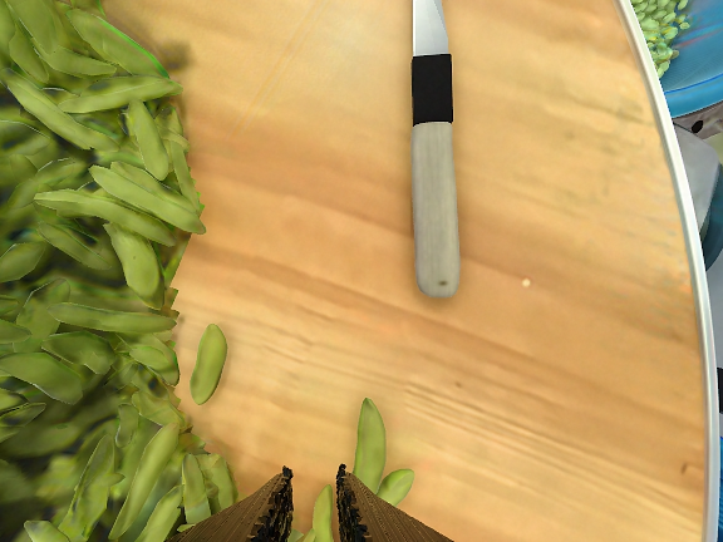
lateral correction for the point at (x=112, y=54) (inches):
3.8 left
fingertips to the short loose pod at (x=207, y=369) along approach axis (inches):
1.5
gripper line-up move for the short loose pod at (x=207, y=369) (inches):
2.1 left, then 1.3 up
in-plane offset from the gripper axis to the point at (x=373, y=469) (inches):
1.0 right, then 0.5 down
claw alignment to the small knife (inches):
2.1 right, then 5.0 up
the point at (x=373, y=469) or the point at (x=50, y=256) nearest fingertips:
point at (x=373, y=469)
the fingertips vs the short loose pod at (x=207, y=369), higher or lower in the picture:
lower
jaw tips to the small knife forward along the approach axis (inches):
1.1
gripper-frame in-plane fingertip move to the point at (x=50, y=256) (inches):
4.6 left, then 3.4 up
